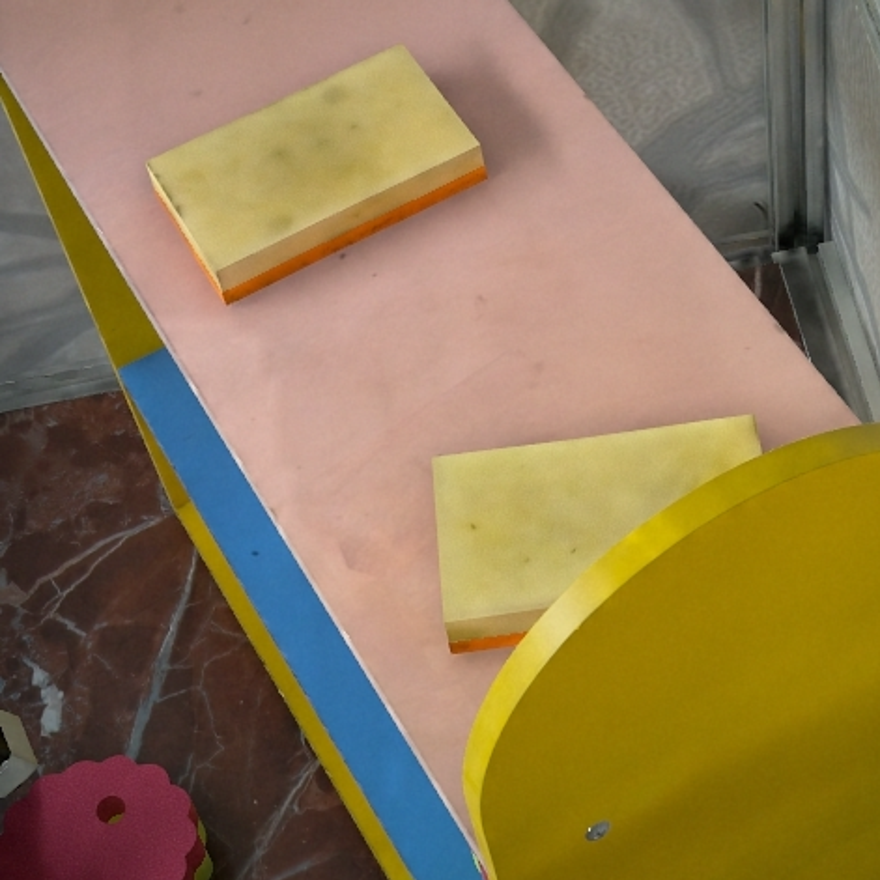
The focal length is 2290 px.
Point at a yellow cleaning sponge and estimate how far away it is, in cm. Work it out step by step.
Location: (363, 165)
Endpoints: (181, 236), (449, 105)
Size in the image = √((449 − 181)² + (236 − 105)²) = 298 px
Physical size ≈ 11.9 cm
Distance from the camera = focal length × physical size / size in the image = 2290 × 11.9 / 298 = 91.4 cm
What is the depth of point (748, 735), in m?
0.755
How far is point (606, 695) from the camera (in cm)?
68.7
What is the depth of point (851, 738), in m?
0.799
